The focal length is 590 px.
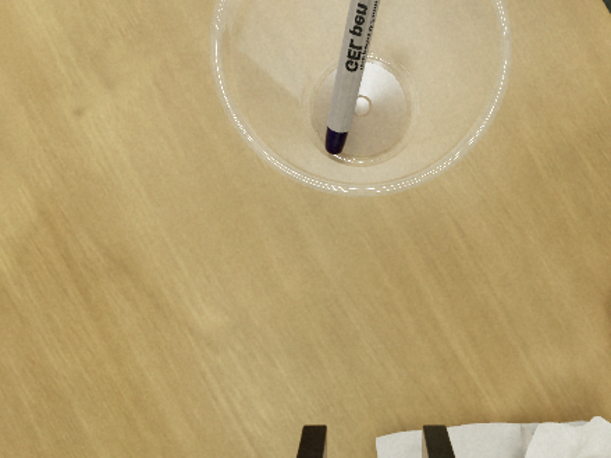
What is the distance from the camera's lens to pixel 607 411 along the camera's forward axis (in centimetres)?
25.0

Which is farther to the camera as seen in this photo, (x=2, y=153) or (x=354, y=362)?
(x=2, y=153)

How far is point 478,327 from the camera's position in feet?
0.846

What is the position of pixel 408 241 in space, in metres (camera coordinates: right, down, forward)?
(0.047, 0.006, 0.263)

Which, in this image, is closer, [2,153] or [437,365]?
[437,365]

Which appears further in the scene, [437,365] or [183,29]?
[183,29]

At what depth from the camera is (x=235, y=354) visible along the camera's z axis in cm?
26.7

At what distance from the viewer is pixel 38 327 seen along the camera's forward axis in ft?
0.906

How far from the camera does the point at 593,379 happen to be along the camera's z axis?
25.1cm

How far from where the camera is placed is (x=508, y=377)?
25.5cm

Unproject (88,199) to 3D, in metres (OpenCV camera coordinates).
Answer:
(-0.097, -0.013, 0.278)

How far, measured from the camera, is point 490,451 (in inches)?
9.89

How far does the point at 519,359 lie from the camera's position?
0.255 meters

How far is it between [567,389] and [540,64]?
0.149 metres

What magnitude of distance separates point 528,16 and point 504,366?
161 millimetres

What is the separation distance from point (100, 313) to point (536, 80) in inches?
8.83

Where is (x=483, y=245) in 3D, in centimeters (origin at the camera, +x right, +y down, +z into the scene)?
(8.1, 0.8, 26.0)

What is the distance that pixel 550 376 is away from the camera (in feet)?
0.831

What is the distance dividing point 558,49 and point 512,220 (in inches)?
3.23

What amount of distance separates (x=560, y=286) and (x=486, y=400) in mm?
62

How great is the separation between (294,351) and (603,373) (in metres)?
0.140
